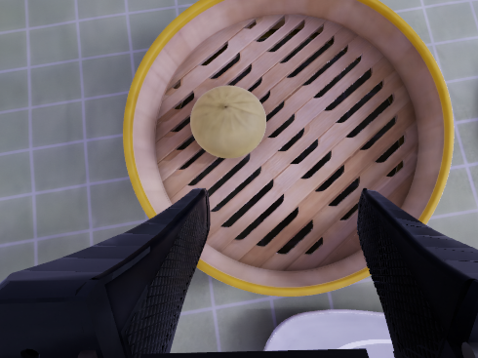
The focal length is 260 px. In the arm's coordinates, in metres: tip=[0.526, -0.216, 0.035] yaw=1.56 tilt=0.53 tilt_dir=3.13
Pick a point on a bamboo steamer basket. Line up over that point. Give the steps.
Bamboo steamer basket: at (154, 106)
Spot straight below the gripper: (279, 198)
Gap right in the picture ≈ -0.098 m
Gap up in the picture ≈ 0.069 m
Picture right, in the arm's axes = (cos(yaw), sin(yaw)) = (cos(1.56), sin(1.56)) = (0.011, 1.000)
Picture up, in the arm's axes = (-sin(yaw), cos(yaw)) = (-1.000, 0.011)
Move = gap right × picture right + gap up × picture up = -0.098 × (0.011, 1.000) + 0.069 × (-1.000, 0.011) = (-0.070, -0.097) m
New position = tip + move = (0.526, -0.216) + (-0.070, -0.097) = (0.456, -0.313) m
Distance to move = √((-0.070)² + (-0.097)²) = 0.120 m
Lined up to begin with (within 0.02 m)? 0.120 ≥ 0.02, so no
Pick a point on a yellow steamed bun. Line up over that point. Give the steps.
Yellow steamed bun: at (216, 131)
Spot straight below the gripper: (279, 198)
Gap right in the picture ≈ -0.042 m
Gap up in the picture ≈ 0.045 m
Picture right, in the arm's axes = (cos(yaw), sin(yaw)) = (cos(1.56), sin(1.56)) = (0.011, 1.000)
Picture up, in the arm's axes = (-sin(yaw), cos(yaw)) = (-1.000, 0.011)
Move = gap right × picture right + gap up × picture up = -0.042 × (0.011, 1.000) + 0.045 × (-1.000, 0.011) = (-0.045, -0.042) m
New position = tip + move = (0.526, -0.216) + (-0.045, -0.042) = (0.481, -0.258) m
Distance to move = √((-0.045)² + (-0.042)²) = 0.062 m
Lined up to begin with (within 0.02 m)? 0.062 ≥ 0.02, so no
